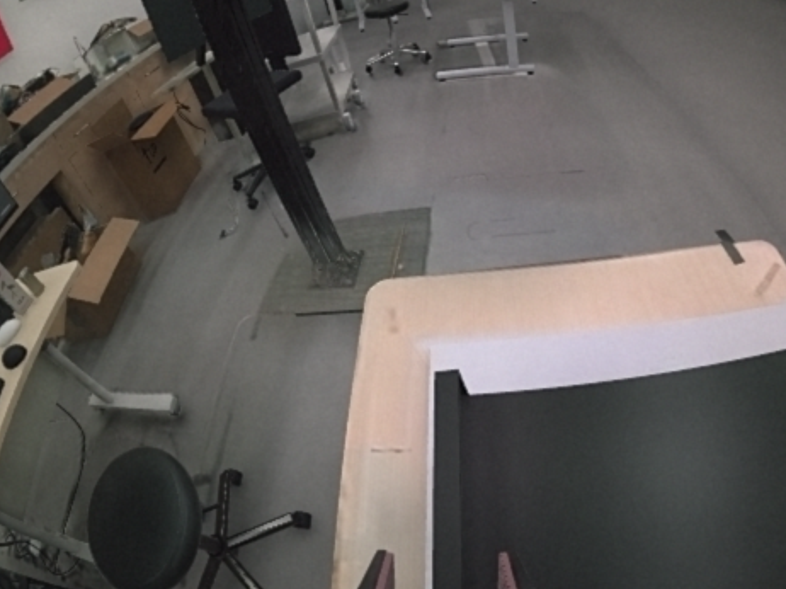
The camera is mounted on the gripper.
<question>Teleop check — nudging the hand 1 centimetre forward, would it still be short of the point at [776, 487]? (Y/N)</question>
<answer>Y</answer>
<question>State the gripper-frame displacement from the fingertips to the point at [616, 475]. I need it in centimeters. Spell it out.</question>
<answer>right ten centimetres, then up two centimetres, then forward six centimetres</answer>
<question>Does the point at [776, 487] appear on the left or right relative to the tool tip?</question>
<answer>right</answer>
